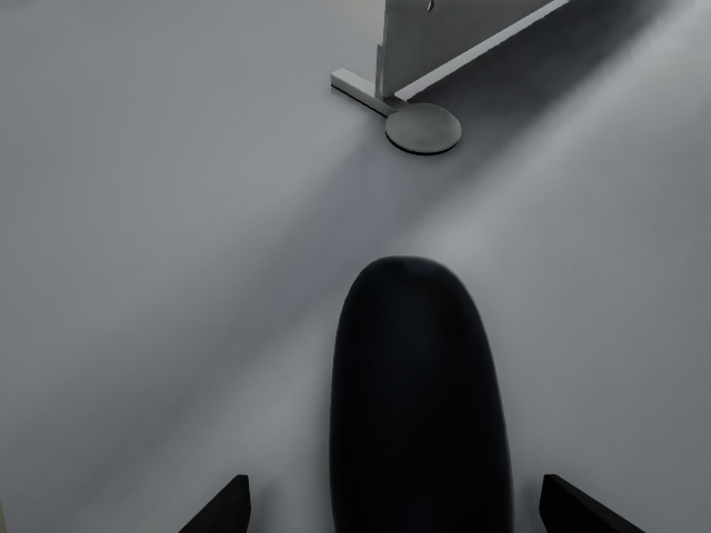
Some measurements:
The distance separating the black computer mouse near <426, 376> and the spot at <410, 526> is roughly 3.3 centimetres.
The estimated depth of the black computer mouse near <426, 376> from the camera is 7.2 centimetres.
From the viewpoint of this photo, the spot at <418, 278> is 8.7 centimetres away.
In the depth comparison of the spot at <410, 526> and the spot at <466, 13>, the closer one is the spot at <410, 526>.
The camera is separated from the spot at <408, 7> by 14.6 centimetres.
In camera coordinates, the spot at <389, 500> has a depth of 6.5 centimetres.
